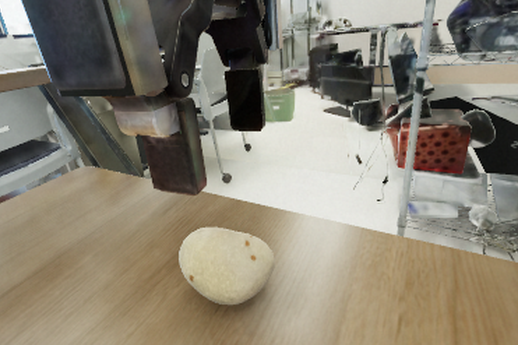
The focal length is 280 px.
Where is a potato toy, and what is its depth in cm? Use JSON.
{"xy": [243, 270], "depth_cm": 14.7}
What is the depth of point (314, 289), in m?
0.164
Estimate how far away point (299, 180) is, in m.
1.722
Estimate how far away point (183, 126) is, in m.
0.099
